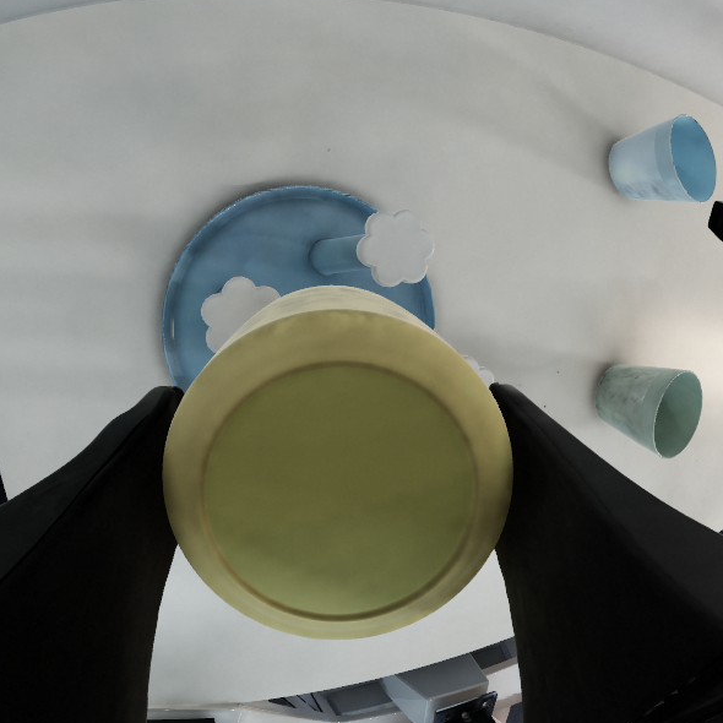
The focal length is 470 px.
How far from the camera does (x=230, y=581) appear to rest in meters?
0.07

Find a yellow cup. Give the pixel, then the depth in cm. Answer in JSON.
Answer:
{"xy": [331, 533], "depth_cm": 6.8}

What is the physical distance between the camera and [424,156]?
31.5 cm

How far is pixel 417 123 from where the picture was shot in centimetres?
30.9

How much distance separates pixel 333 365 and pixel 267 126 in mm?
272

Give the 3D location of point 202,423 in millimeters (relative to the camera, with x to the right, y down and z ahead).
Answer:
(-23, 9, 65)

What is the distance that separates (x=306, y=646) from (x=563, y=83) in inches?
21.39

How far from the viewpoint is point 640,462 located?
441 millimetres

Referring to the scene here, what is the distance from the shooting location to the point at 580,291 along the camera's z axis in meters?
0.38

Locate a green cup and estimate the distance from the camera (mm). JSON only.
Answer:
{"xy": [626, 391], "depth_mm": 355}

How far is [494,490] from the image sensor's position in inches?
2.71

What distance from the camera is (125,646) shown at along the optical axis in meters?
0.06

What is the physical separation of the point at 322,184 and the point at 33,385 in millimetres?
240

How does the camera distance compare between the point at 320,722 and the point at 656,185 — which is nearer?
the point at 656,185

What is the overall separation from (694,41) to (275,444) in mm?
492

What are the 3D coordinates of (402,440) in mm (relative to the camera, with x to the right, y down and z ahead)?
(6, 11, 67)

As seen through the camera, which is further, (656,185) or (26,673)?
(656,185)

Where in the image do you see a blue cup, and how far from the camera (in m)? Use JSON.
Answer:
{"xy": [681, 175], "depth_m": 0.340}

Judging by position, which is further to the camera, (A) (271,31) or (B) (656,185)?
(B) (656,185)

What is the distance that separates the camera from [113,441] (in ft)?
0.21
